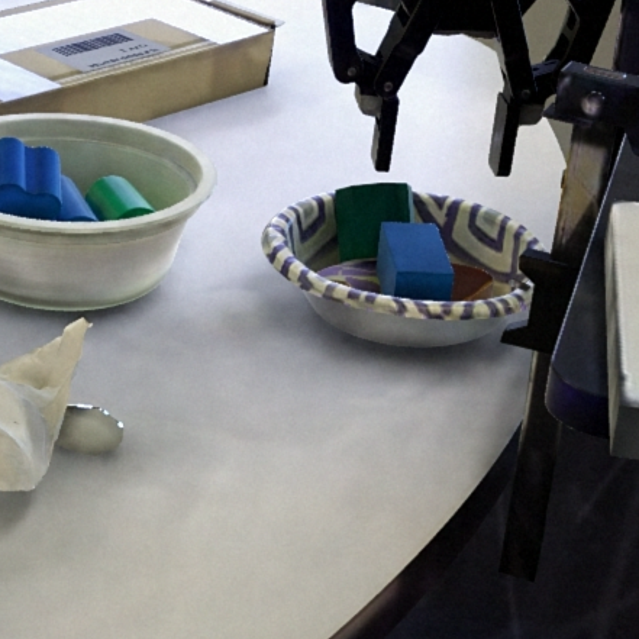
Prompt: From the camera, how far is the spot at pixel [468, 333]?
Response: Depth: 100.4 cm.

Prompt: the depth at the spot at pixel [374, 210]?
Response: Its depth is about 104.8 cm.

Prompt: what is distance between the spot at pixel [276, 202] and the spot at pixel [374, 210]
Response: roughly 13.5 cm

